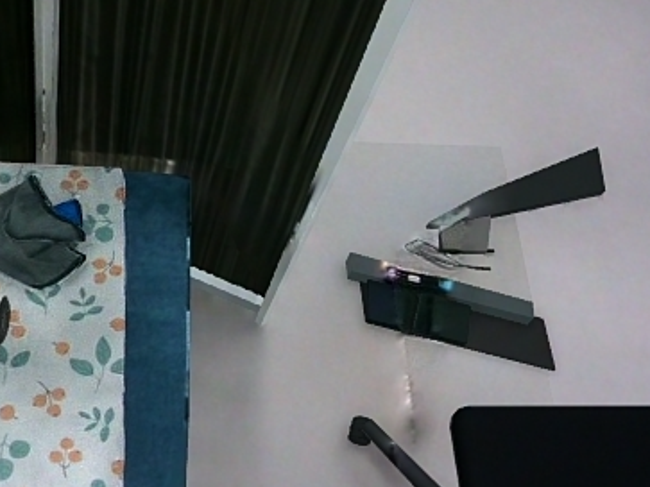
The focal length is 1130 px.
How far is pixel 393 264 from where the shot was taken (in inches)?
110.32

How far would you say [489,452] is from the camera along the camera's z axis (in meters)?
2.129

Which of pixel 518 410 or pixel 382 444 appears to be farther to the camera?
pixel 382 444

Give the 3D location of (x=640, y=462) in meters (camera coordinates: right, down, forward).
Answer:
(0.579, 0.405, 2.188)

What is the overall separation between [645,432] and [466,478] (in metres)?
0.370

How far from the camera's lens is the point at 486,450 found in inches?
83.84

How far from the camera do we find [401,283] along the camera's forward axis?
2.783m

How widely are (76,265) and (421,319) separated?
1.118m

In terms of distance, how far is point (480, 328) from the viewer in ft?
9.246

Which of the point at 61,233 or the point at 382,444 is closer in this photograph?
the point at 61,233

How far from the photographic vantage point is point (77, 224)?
1889mm

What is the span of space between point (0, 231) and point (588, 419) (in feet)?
3.754

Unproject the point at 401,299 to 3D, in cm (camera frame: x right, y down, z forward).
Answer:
(18.4, 13.6, 278.1)

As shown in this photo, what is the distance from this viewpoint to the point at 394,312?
2761 millimetres

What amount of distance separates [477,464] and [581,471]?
0.196 meters

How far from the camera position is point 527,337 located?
9.302ft
